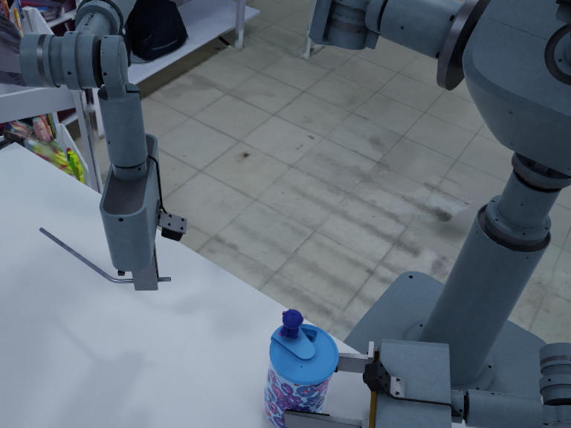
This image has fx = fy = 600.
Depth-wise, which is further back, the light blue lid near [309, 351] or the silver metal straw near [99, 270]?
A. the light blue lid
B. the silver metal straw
B
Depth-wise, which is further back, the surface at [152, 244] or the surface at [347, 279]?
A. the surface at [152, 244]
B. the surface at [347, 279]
B
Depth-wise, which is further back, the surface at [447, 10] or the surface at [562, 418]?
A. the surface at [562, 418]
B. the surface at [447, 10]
B
